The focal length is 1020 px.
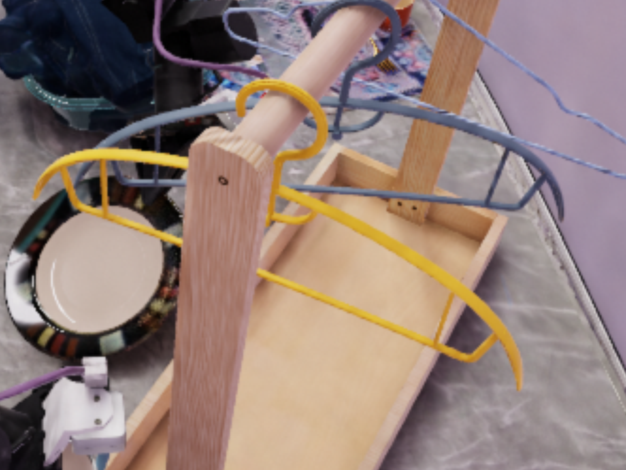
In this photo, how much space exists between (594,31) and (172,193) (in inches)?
21.39

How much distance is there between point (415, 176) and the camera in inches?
49.46

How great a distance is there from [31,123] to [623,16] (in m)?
0.757

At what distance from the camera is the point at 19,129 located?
135.1 cm

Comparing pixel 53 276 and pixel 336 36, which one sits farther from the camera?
pixel 53 276

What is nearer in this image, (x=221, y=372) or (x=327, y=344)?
(x=221, y=372)

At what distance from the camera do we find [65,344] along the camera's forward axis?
1129 mm

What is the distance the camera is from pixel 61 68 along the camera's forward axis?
4.265ft

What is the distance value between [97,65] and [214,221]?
2.372 feet

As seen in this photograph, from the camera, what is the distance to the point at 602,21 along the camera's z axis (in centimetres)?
116.9

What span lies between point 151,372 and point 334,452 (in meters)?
0.219

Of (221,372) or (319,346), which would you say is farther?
(319,346)

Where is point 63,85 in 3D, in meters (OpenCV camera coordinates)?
(-0.326, -0.195, 1.308)

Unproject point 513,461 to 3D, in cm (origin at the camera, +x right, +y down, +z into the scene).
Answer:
(21.1, 24.0, 111.8)

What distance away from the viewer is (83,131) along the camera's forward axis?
1.361m

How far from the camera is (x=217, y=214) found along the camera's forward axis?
0.595 m

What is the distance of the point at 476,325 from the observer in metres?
1.228
